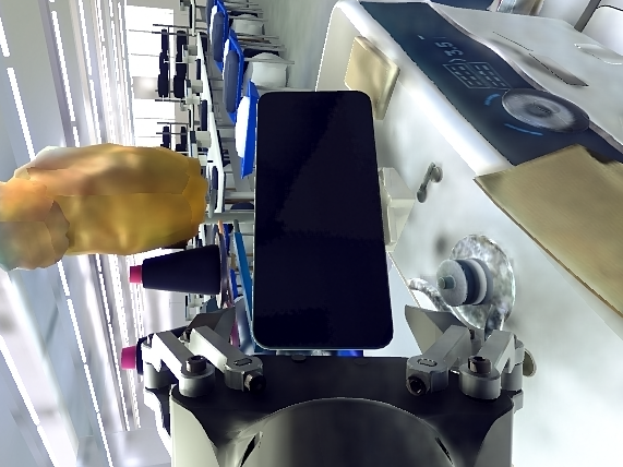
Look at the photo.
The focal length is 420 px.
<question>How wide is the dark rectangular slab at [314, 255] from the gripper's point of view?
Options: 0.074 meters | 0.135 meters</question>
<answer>0.074 meters</answer>
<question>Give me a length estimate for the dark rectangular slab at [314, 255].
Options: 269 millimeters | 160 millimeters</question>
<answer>160 millimeters</answer>
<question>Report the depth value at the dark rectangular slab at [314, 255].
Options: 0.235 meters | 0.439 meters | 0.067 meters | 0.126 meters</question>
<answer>0.235 meters</answer>
